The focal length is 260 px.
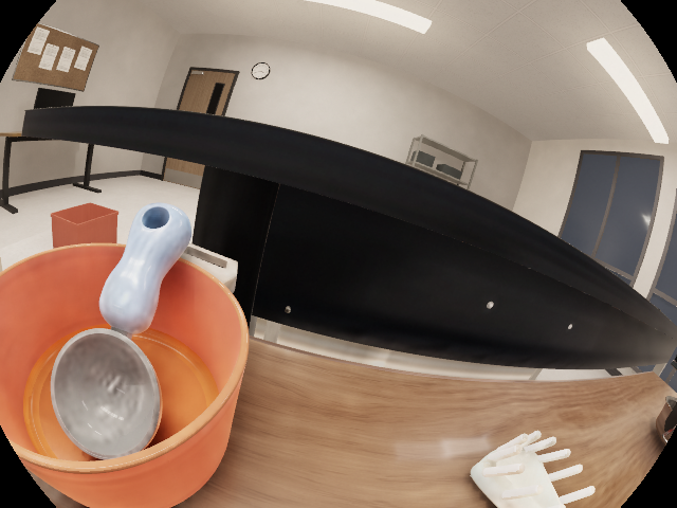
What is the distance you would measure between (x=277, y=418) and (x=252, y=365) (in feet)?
0.09

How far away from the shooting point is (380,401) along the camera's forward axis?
0.329 ft

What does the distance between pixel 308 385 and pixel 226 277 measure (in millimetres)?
56

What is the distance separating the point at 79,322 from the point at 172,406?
53 millimetres

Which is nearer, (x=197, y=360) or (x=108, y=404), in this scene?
(x=108, y=404)

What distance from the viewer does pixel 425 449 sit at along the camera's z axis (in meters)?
0.08

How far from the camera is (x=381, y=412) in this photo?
0.310 ft

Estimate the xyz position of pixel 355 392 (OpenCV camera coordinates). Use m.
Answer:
(0.008, 0.060, 0.103)

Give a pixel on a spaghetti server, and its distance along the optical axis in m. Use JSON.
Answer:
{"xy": [502, 468], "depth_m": 0.053}

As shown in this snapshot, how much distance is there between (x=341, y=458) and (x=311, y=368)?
0.05 meters

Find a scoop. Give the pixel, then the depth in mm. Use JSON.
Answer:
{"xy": [120, 423], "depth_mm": 46}

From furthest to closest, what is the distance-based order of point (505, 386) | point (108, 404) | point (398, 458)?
point (505, 386)
point (398, 458)
point (108, 404)

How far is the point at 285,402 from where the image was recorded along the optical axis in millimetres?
87

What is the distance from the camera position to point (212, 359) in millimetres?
79

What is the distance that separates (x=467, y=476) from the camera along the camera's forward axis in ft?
0.21

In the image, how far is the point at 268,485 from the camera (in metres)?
0.05

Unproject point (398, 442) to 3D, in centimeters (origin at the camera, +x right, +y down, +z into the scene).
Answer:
(2.3, 7.2, 8.0)

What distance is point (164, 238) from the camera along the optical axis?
0.223 feet

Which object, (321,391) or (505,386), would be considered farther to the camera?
(505,386)
